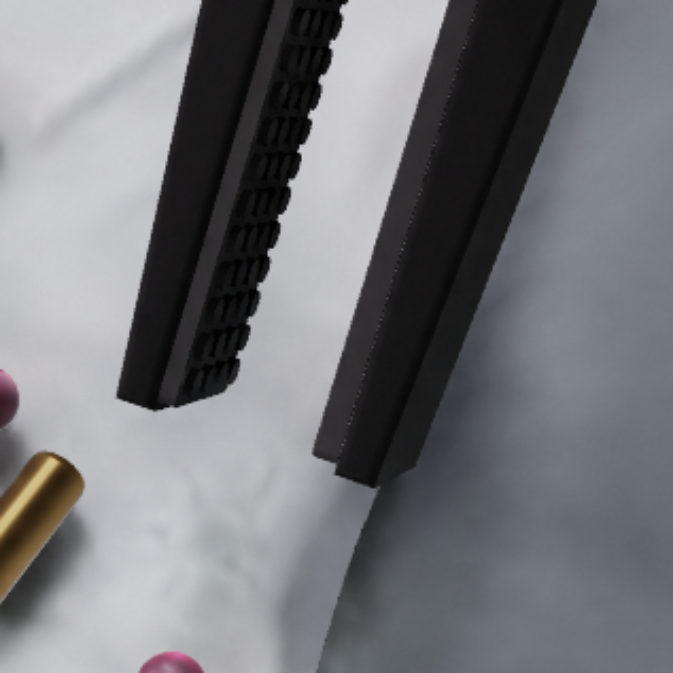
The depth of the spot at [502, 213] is 31.6 centimetres.
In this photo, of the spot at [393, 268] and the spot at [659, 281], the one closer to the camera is the spot at [393, 268].
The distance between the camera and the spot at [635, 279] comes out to 36.0 centimetres.
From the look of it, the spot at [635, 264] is 36.2 centimetres from the camera.
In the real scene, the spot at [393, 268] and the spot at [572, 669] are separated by 5.3 centimetres, point to point.
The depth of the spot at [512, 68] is 30.2 centimetres.
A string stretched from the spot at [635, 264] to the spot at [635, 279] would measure 0.2 centimetres.
